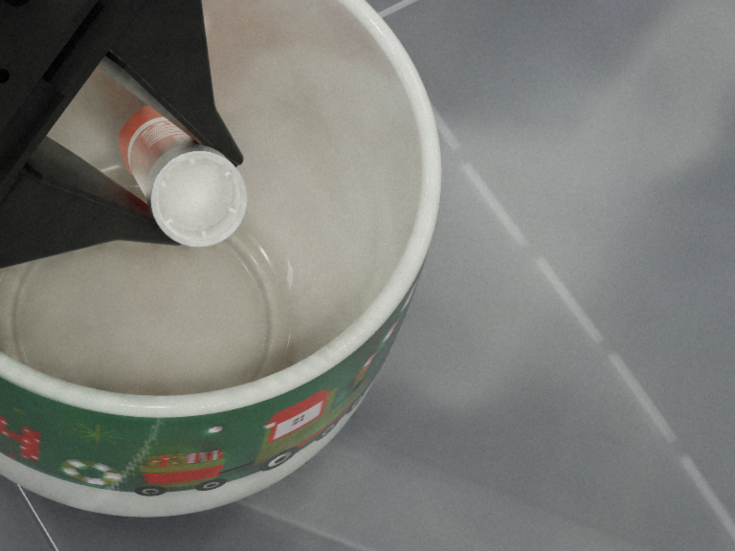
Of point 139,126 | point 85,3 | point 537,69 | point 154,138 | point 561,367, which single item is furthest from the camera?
point 537,69

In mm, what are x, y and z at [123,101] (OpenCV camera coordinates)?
(-58, -42, 565)

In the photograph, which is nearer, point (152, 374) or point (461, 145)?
point (152, 374)

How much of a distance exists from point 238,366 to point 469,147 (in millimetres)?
91

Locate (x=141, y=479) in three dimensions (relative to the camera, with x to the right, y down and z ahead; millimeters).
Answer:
(-47, 43, 492)

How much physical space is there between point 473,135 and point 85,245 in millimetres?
185

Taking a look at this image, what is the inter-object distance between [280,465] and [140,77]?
12.1cm

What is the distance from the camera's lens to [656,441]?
0.57 metres

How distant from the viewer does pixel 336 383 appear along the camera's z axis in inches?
18.97

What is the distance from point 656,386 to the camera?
0.58m

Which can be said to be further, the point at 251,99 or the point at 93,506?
the point at 251,99

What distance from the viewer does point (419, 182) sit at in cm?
49.5

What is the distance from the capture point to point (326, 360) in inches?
18.49

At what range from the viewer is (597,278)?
0.59 metres

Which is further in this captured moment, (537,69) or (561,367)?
(537,69)

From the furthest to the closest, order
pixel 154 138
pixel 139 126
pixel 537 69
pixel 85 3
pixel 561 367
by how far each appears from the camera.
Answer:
1. pixel 537 69
2. pixel 561 367
3. pixel 139 126
4. pixel 154 138
5. pixel 85 3

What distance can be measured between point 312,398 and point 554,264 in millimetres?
128

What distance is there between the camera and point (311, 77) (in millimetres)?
542

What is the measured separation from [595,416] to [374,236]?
0.07 m

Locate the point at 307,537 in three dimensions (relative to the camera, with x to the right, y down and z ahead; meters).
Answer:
(-0.014, 0.061, 0.547)

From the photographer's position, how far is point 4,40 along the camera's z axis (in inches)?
15.31

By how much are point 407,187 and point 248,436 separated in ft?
0.23

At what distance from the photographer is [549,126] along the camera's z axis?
0.61 m
